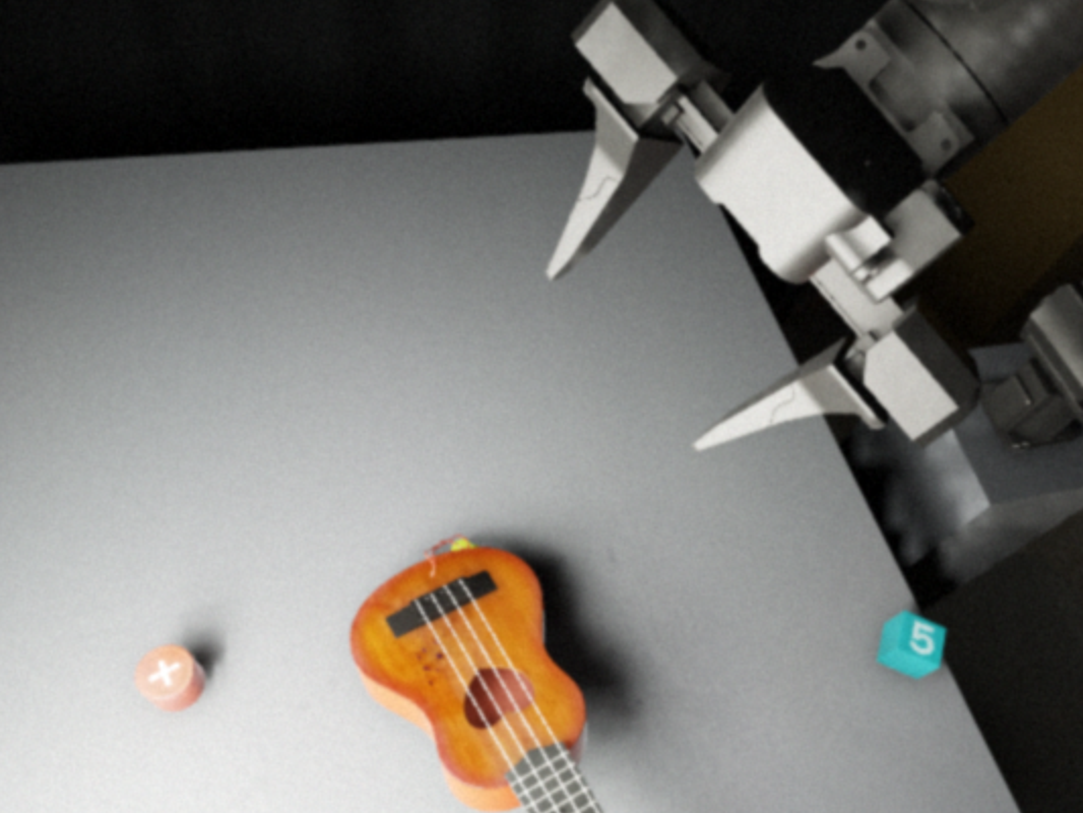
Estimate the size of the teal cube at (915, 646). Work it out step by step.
Actual size ~ 3.9 cm
Opposite edges: (882, 633), (940, 656)
Size in pixels = sqrt((940 - 882)**2 + (656 - 633)**2) = 62 px
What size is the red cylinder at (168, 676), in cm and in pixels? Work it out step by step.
Actual size ~ 3.8 cm
Opposite edges: (147, 654), (194, 702)
Size in pixels = sqrt((194 - 147)**2 + (702 - 654)**2) = 67 px
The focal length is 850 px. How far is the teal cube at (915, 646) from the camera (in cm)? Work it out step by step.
Distance = focal length * actual size / size in pixels = 850 * 3.9 / 62 = 53.5 cm
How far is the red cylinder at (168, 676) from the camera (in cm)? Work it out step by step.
Distance = focal length * actual size / size in pixels = 850 * 3.8 / 67 = 48.2 cm
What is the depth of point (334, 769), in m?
0.471
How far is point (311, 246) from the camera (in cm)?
64.4
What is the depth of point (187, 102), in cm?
83.2
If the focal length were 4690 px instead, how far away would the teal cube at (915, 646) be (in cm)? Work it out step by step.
Distance = focal length * actual size / size in pixels = 4690 * 3.9 / 62 = 295.0 cm
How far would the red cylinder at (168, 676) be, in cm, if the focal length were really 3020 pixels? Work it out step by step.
Distance = focal length * actual size / size in pixels = 3020 * 3.8 / 67 = 171.3 cm
